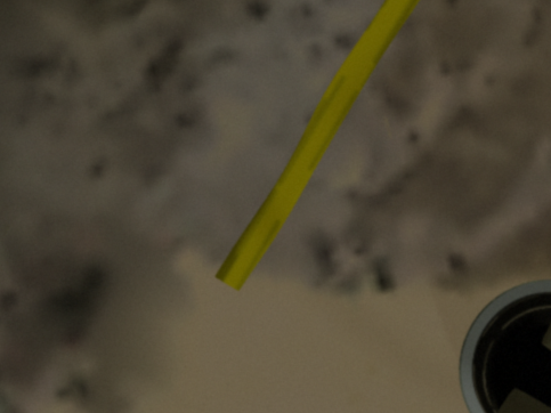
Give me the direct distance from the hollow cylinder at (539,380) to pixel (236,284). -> Looks like 11 centimeters.
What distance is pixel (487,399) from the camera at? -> 105 centimeters, roughly.
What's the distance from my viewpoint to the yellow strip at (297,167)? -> 112 centimeters.
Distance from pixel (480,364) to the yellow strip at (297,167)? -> Close to 12 centimeters.
